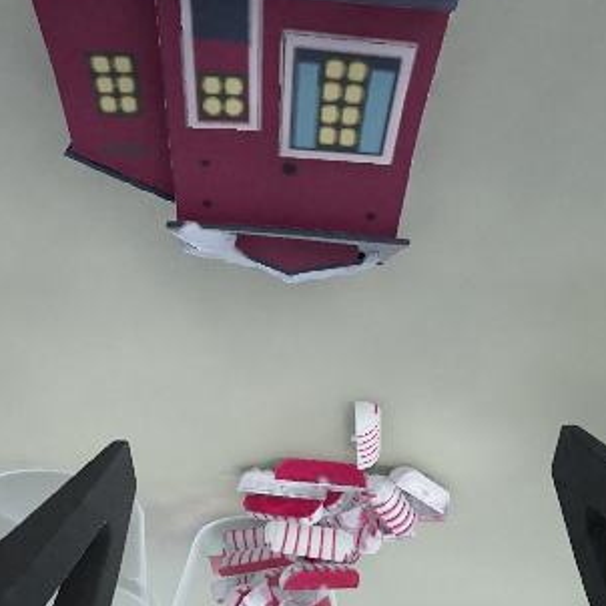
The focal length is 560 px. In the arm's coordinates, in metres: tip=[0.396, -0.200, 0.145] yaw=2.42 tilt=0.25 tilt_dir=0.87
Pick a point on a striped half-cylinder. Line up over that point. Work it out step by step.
Striped half-cylinder: at (314, 546)
Spot straight below the gripper: (336, 273)
Gap right in the image ≈ -0.005 m
Gap up in the image ≈ -0.240 m
Image right, in the arm's axes = (cos(yaw), sin(yaw)) = (cos(2.42), sin(2.42)) = (-0.751, 0.661)
Image up, in the arm's axes = (-sin(yaw), cos(yaw)) = (-0.661, -0.751)
Move = gap right * image right + gap up * image up = -0.005 * (-0.751, 0.661) + (-0.240) * (-0.661, -0.751) = (0.162, 0.177) m
Target = tip + move = (0.396, -0.200) + (0.162, 0.177) = (0.558, -0.023) m
Distance to move = sqrt(0.162^2 + 0.177^2) = 0.240 m
Already lined up (within 0.02 m)? 0.240 >= 0.02, so no
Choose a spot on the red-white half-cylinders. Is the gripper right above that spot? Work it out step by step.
Red-white half-cylinders: at (316, 474)
Spot straight below the gripper: (336, 273)
Gap right in the image ≈ -0.004 m
Gap up in the image ≈ -0.203 m
Image right, in the arm's axes = (cos(yaw), sin(yaw)) = (cos(2.42), sin(2.42)) = (-0.751, 0.661)
Image up, in the arm's axes = (-sin(yaw), cos(yaw)) = (-0.661, -0.751)
Move = gap right * image right + gap up * image up = -0.004 * (-0.751, 0.661) + (-0.203) * (-0.661, -0.751) = (0.137, 0.150) m
Target = tip + move = (0.396, -0.200) + (0.137, 0.150) = (0.533, -0.050) m
Distance to move = sqrt(0.137^2 + 0.150^2) = 0.203 m
Lined up (within 0.02 m)? 0.203 >= 0.02, so no
